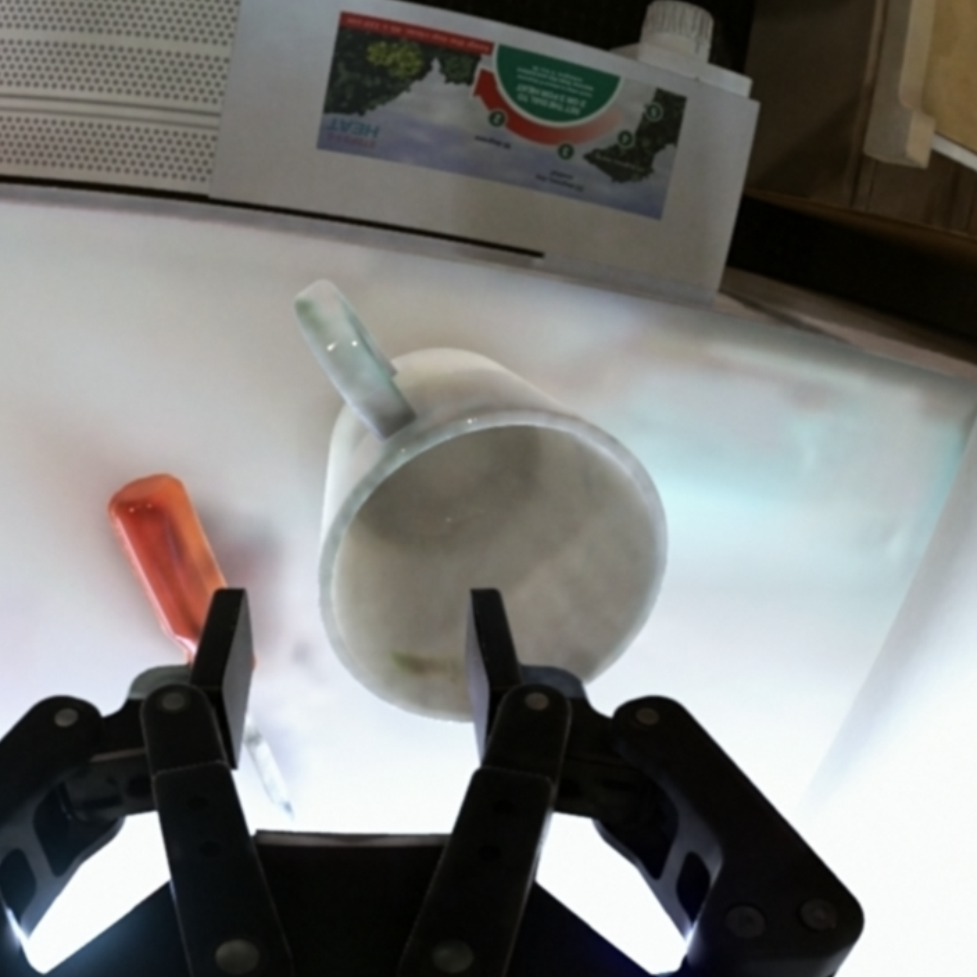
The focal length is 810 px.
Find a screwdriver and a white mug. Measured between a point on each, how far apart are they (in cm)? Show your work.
Screwdriver: at (170, 521), depth ≈ 27.4 cm
White mug: at (475, 455), depth ≈ 30.2 cm
Gap in the image plane ≈ 11.1 cm
Depth gap = 30.2 - 27.4 = 2.8 cm
Distance = sqrt(gap in the image plane^2 + depth gap^2) = sqrt(11.1^2 + 2.8^2) = 11.4 cm
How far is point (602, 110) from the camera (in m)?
0.410
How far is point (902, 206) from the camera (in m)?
0.624
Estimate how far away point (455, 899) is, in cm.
8.8
